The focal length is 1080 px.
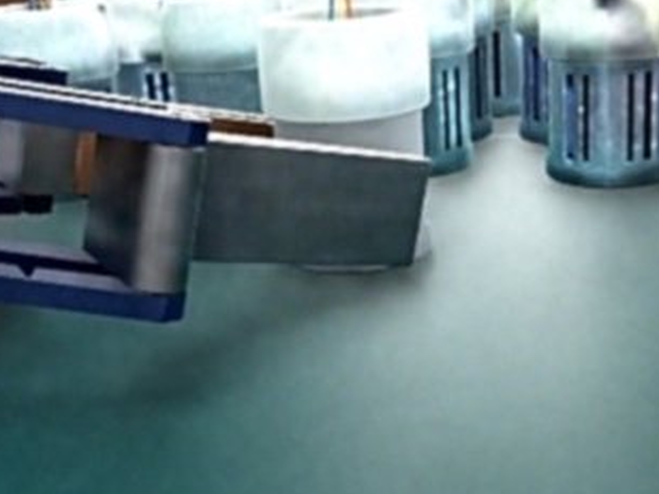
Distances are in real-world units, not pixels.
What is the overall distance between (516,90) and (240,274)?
0.169 metres

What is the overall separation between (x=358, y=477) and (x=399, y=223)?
73mm

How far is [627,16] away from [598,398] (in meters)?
0.126

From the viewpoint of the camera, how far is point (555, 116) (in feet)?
0.920

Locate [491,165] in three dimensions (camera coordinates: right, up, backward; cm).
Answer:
(4.6, 2.3, -30.8)

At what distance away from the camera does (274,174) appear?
7.57 inches

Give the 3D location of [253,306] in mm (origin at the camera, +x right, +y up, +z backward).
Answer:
(-15, -12, -214)

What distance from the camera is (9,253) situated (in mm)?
176

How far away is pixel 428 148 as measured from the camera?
0.296 m

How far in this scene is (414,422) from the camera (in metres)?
0.163

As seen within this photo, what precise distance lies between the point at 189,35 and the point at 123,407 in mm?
141

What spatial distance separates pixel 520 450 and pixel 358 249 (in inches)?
2.55

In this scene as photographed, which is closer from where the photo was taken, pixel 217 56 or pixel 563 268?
pixel 563 268

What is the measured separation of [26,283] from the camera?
0.528 ft

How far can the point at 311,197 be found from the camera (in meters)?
0.198

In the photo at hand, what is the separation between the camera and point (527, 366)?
0.586ft

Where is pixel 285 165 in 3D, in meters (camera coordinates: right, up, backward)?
(-0.008, 0.015, -0.193)

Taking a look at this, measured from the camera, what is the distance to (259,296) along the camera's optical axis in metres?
0.219

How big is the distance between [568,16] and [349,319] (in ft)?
0.356
